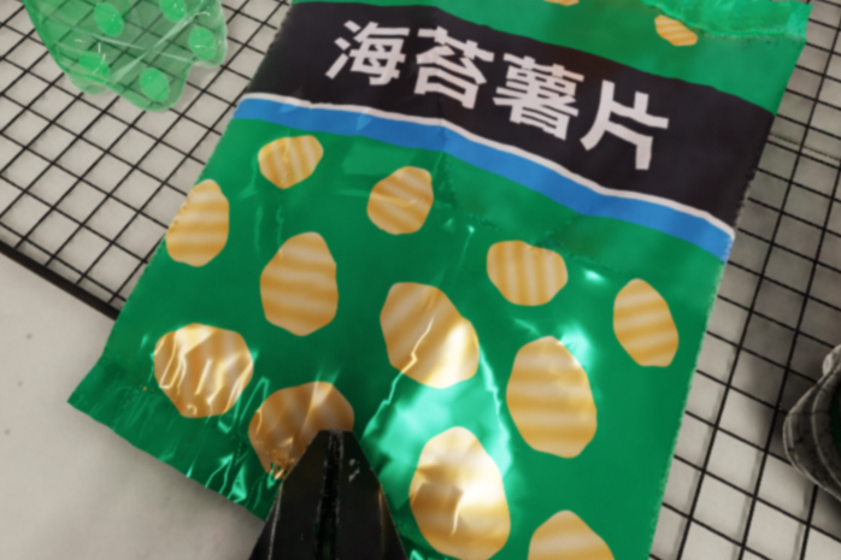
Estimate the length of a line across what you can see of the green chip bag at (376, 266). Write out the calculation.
Actual size ≈ 13.2 cm
Edges: (179, 209), (698, 361)
Size in the image = √((698 - 179)² + (361 - 209)²) = 541 px
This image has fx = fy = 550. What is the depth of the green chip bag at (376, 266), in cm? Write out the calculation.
Distance = focal length × actual size / size in the image = 550 × 13.2 / 541 = 13.4 cm
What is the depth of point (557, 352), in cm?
12.3
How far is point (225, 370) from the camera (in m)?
0.132
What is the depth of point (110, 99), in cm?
19.5
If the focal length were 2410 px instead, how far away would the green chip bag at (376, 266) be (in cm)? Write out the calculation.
Distance = focal length × actual size / size in the image = 2410 × 13.2 / 541 = 58.8 cm
